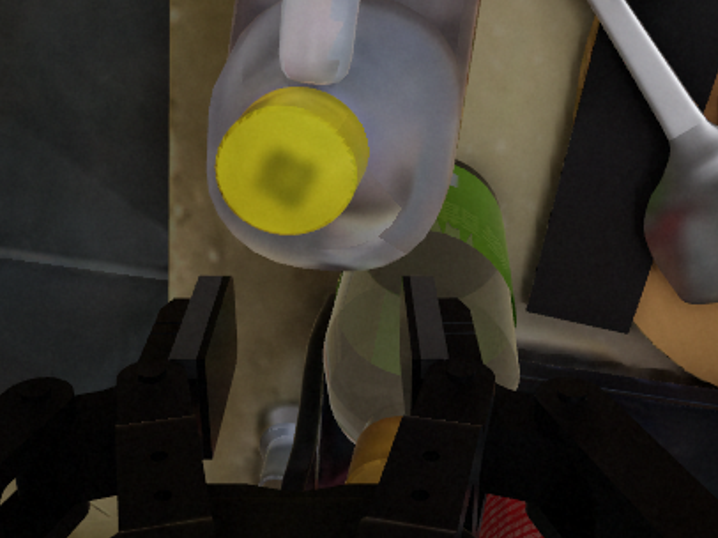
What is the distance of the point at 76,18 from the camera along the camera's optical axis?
738 mm

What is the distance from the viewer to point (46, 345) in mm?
723

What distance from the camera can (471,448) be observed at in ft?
0.476

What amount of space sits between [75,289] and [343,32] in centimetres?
59.1

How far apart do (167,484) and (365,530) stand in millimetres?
30

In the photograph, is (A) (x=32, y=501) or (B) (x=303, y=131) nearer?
(A) (x=32, y=501)

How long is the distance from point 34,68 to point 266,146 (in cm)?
57.6

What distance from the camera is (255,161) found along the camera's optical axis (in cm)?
24.8

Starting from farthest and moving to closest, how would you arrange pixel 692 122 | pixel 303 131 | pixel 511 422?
pixel 692 122 → pixel 303 131 → pixel 511 422

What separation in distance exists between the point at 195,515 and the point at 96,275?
2.364 ft

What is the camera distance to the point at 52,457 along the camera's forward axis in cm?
16.6

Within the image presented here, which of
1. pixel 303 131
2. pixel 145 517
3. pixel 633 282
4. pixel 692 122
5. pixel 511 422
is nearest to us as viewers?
pixel 145 517

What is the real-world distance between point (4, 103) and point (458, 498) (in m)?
0.724

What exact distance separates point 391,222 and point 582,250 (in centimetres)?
23.6

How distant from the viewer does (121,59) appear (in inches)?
29.41

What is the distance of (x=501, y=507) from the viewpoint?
0.465 metres

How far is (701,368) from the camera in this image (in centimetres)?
52.7

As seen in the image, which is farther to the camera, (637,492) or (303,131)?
(303,131)

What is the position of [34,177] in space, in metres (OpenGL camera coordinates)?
(-0.262, 0.073, -0.802)

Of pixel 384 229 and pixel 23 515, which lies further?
pixel 384 229

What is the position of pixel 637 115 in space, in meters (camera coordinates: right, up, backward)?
(0.131, 0.072, -0.466)

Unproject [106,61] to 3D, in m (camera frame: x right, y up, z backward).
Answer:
(-0.190, 0.157, -0.749)

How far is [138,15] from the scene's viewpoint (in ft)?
2.393
